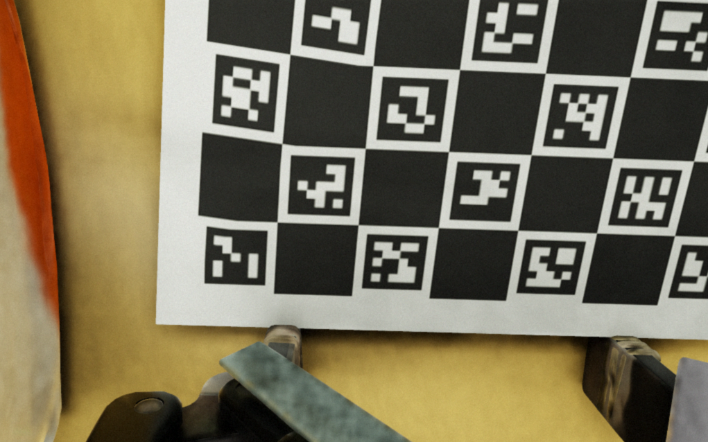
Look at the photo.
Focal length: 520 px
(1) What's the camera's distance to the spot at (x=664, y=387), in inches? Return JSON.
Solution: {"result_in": 5}
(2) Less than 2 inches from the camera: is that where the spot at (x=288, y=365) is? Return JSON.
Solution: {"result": false}
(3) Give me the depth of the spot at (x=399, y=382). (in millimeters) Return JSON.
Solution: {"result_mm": 157}
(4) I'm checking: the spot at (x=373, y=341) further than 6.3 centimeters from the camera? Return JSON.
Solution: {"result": true}
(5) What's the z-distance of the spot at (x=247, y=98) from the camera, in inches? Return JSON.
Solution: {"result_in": 5}
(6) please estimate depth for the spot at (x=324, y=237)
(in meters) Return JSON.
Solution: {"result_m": 0.13}
